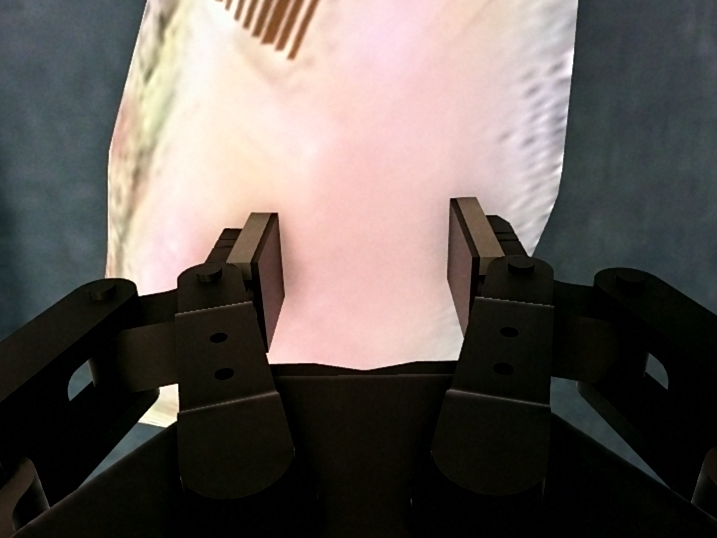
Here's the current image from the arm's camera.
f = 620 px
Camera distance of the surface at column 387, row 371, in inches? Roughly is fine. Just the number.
4

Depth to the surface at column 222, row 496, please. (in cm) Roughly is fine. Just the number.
6

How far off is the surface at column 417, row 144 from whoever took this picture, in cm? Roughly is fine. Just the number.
15

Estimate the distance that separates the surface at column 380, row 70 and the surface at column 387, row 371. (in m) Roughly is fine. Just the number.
0.08

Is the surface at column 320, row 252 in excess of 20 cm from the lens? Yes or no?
no

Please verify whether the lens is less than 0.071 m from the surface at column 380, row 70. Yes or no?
no

